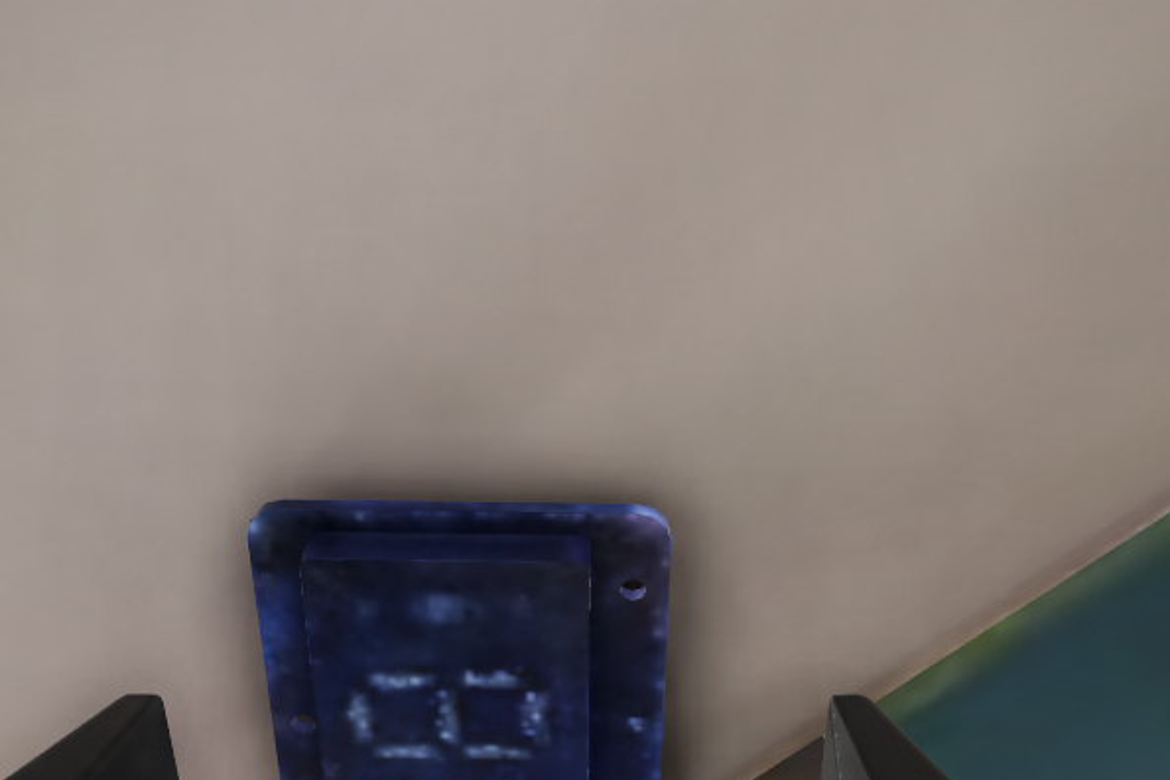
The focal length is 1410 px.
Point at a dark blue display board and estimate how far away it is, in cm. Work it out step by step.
Location: (526, 719)
Edges: (267, 692), (665, 692)
Size in the image = 665 - 267 = 398 px
True size ≈ 3.3 cm
Distance = focal length * true size / size in the image = 1410 * 3.3 / 398 = 11.7 cm
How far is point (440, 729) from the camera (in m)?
0.115
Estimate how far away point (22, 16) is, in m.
0.095
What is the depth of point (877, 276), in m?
0.104
